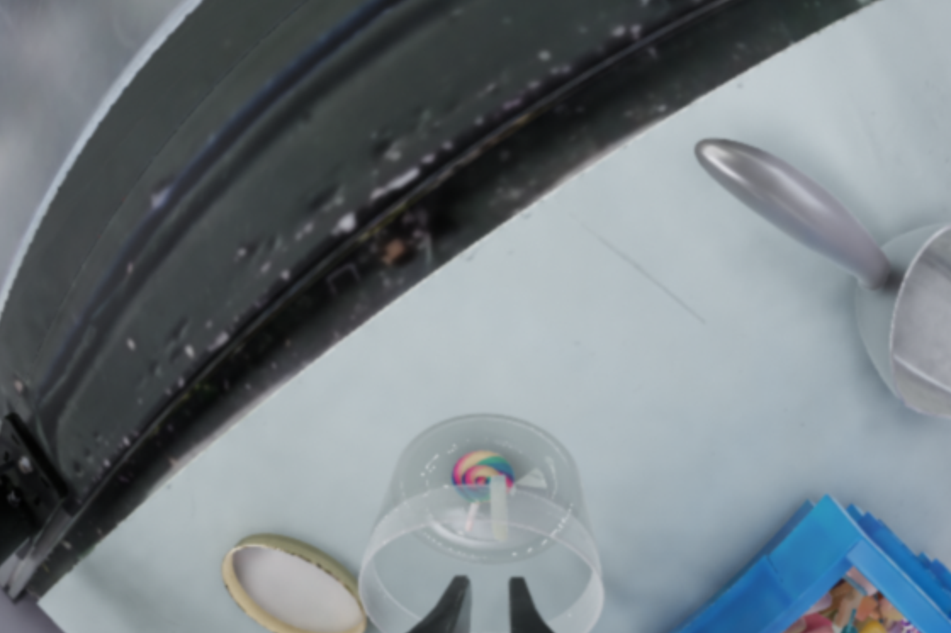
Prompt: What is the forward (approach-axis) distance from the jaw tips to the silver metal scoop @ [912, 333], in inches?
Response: 0.6 in or so.

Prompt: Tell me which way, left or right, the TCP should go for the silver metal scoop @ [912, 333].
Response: Right, judging by the image.

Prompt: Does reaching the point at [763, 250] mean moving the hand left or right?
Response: Confirmed: right.

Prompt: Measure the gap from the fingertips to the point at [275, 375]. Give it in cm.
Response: Close to 13.7 cm.

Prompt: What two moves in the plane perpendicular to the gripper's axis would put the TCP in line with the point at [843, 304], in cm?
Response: The gripper should go 15.4 cm right and 11.1 cm up.

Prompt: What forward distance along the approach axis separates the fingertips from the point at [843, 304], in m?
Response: 0.021 m in the pointing direction.

